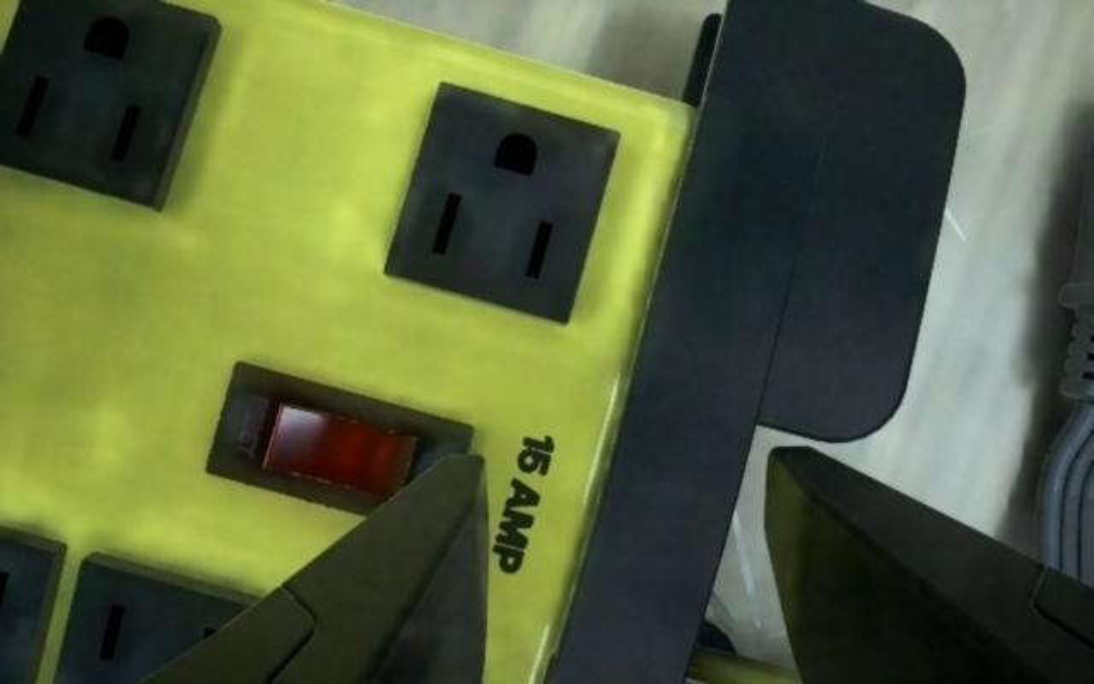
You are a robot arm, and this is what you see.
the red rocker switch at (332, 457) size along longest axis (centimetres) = 1.8
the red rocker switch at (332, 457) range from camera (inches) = 5.2
